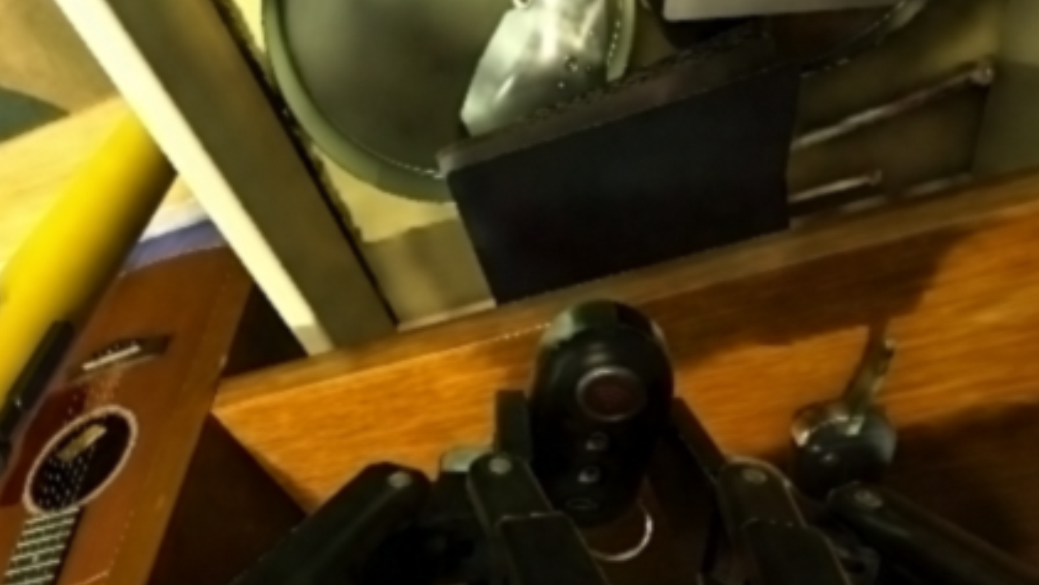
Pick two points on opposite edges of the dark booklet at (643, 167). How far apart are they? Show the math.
Real span ≈ 12.3 cm
Opposite edges: (469, 235), (796, 108)
Span in the image = √((796 − 469)² + (235 − 108)²) = 351 px
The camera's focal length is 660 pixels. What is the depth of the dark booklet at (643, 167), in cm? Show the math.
Distance = focal length × real span ÷ span in the image = 660 × 12.3 ÷ 351 = 23.1 cm
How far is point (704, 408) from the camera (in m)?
0.231
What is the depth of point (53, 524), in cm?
58.8
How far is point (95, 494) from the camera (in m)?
0.604
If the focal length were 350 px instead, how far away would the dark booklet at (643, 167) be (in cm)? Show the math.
Distance = focal length × real span ÷ span in the image = 350 × 12.3 ÷ 351 = 12.3 cm
